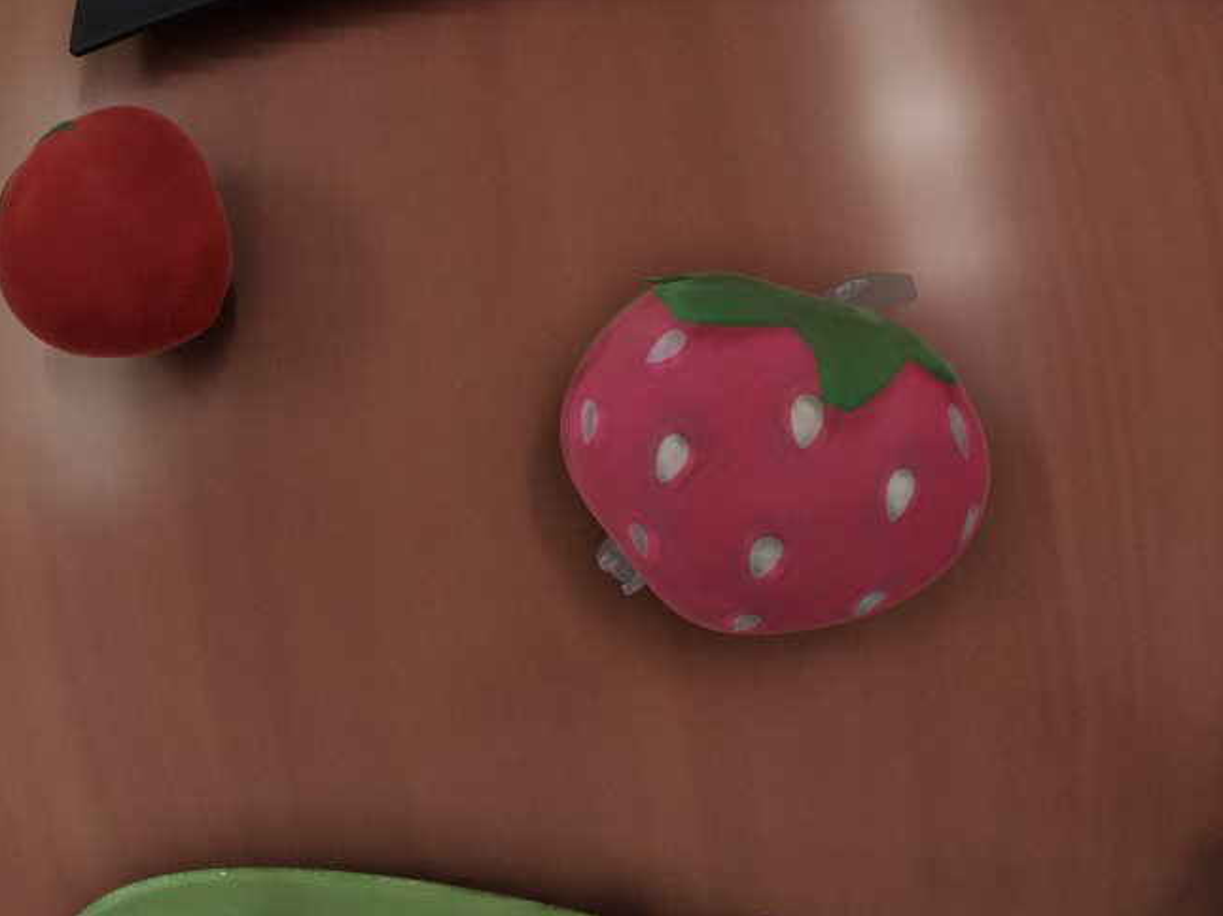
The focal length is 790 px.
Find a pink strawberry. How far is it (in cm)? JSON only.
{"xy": [849, 477], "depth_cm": 11.7}
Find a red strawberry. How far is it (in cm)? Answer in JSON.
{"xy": [154, 241], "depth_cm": 12.1}
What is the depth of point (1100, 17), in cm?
17.0
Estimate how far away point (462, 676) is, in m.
0.16
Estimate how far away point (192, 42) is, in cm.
16.3
